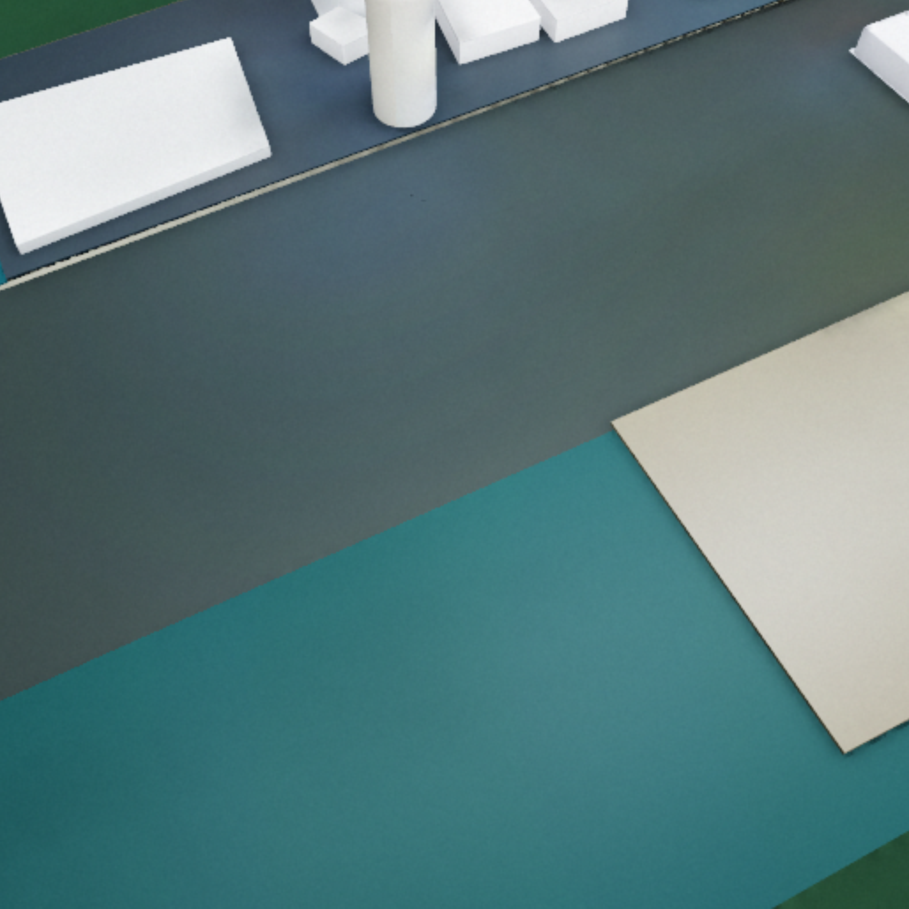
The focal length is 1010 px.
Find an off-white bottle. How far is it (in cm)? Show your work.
Location: (411, 15)
Opposite edges: (366, 16), (434, 15)
Span in the image = √((434 - 366)² + (16 - 15)²) = 68 px
Physical span ≈ 5.7 cm
Depth = focal length × physical span / span in the image = 1010 × 5.7 / 68 = 84.7 cm
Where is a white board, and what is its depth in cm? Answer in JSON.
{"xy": [161, 142], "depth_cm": 91.2}
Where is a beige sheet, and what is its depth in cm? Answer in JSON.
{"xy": [874, 614], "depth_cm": 64.2}
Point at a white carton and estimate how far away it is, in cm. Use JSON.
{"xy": [467, 6], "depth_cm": 97.3}
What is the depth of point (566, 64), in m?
0.956
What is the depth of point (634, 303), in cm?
80.8
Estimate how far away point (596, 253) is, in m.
0.839
